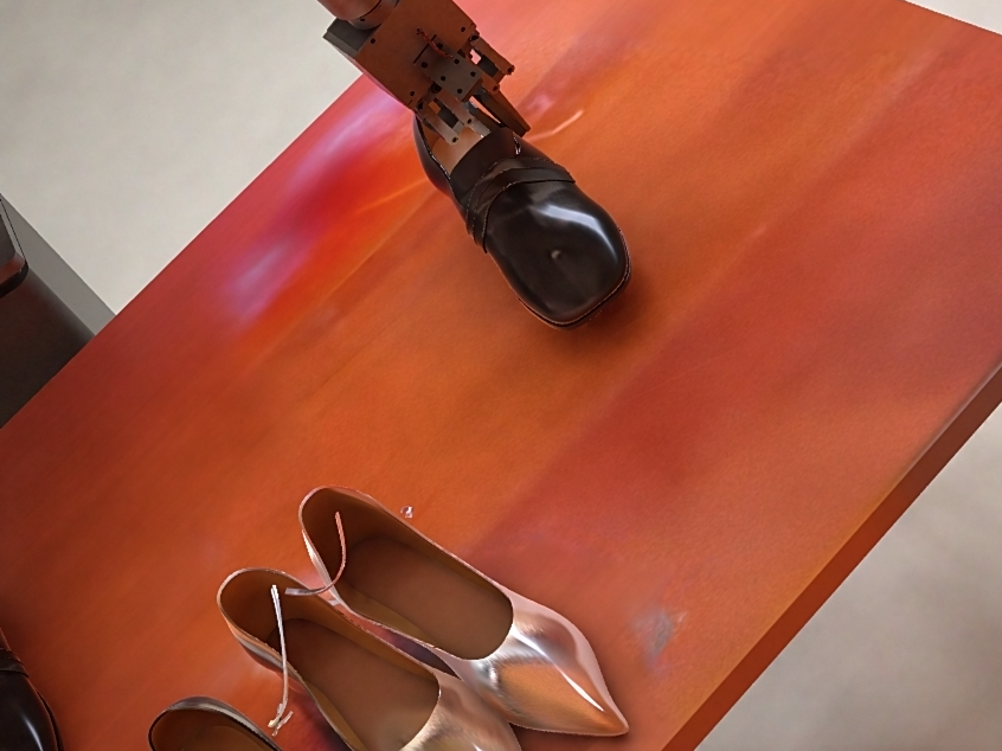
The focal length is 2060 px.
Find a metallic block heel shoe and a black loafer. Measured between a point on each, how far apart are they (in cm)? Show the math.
Metallic block heel shoe: at (411, 575), depth ≈ 146.4 cm
Black loafer: at (532, 219), depth ≈ 158.2 cm
Gap across the image ≈ 26.9 cm
Depth gap = 158.2 - 146.4 = 11.8 cm
Total distance = sqrt(gap across the image^2 + depth gap^2) = sqrt(26.9^2 + 11.8^2) = 29.4 cm
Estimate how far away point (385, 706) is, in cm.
142.8
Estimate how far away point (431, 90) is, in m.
1.55
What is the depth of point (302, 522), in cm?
141.0
